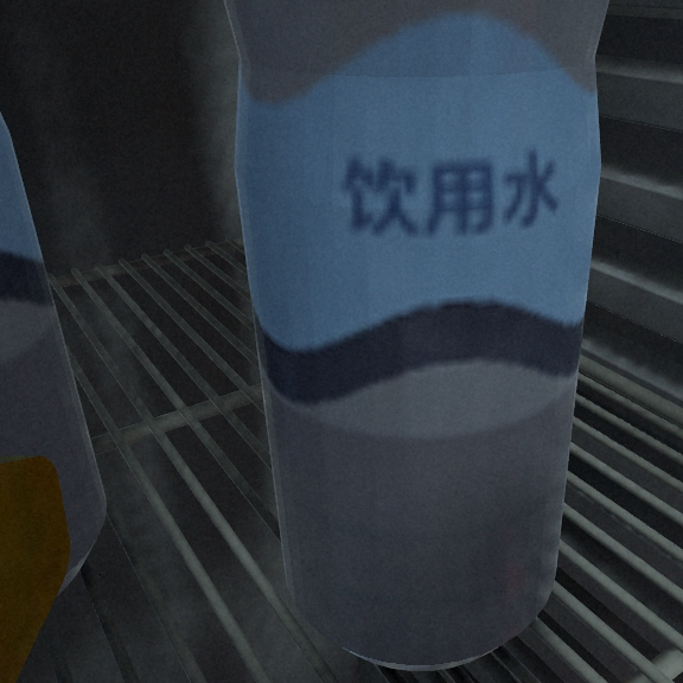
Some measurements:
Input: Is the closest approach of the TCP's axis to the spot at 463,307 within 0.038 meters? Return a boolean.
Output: true
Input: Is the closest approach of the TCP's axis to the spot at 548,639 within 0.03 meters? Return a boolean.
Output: false
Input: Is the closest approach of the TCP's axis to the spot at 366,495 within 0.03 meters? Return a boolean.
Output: true
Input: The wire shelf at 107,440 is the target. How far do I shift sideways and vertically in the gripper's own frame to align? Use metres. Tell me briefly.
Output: Go 0.086 meters left and 0.053 meters down.
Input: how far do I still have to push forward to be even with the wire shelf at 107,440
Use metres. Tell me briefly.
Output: I'd say 0.116 meters.
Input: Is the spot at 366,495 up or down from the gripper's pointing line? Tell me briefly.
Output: The gripper should go down.
